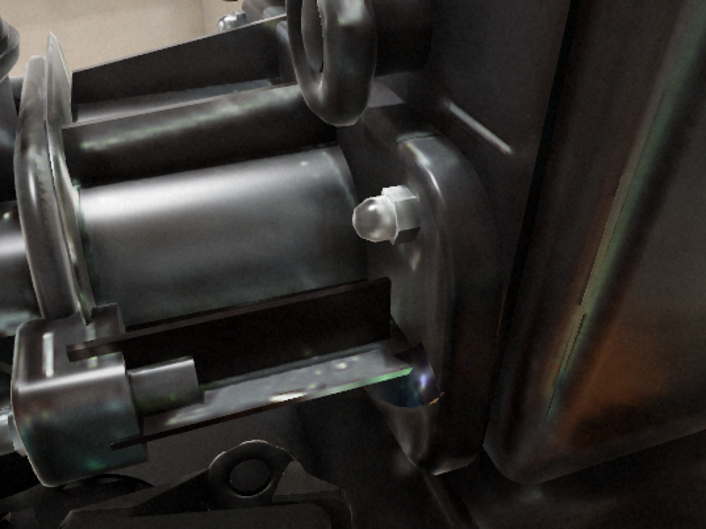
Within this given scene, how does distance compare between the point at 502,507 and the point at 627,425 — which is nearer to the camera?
the point at 627,425

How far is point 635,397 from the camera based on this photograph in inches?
5.43

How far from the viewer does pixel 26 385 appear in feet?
0.400

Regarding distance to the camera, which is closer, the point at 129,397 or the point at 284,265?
the point at 129,397

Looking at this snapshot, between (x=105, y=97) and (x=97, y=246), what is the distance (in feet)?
0.242

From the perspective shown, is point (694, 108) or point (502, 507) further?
point (502, 507)

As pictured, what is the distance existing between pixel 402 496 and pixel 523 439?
0.256 feet

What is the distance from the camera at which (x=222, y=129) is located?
0.528 feet

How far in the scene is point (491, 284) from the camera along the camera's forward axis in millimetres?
124

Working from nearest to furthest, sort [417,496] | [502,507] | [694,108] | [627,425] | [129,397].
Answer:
[694,108], [129,397], [627,425], [502,507], [417,496]

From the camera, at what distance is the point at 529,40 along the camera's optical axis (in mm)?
103

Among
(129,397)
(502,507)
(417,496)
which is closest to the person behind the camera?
(129,397)

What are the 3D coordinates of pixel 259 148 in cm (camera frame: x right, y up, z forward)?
(-2.3, 2.8, 16.7)

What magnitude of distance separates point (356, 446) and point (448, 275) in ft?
0.488

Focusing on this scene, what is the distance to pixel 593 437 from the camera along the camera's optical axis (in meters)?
0.144

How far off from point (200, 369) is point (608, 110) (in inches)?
3.56

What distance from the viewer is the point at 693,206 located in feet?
0.336

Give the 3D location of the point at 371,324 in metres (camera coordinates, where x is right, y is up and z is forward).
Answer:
(0.004, -0.013, 0.147)

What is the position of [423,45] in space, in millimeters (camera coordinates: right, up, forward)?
(13, 41, 128)

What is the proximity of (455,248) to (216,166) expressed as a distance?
7.0cm

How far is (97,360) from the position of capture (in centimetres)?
12.7

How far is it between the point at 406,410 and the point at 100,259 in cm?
7.8

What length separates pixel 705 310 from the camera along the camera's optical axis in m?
0.124
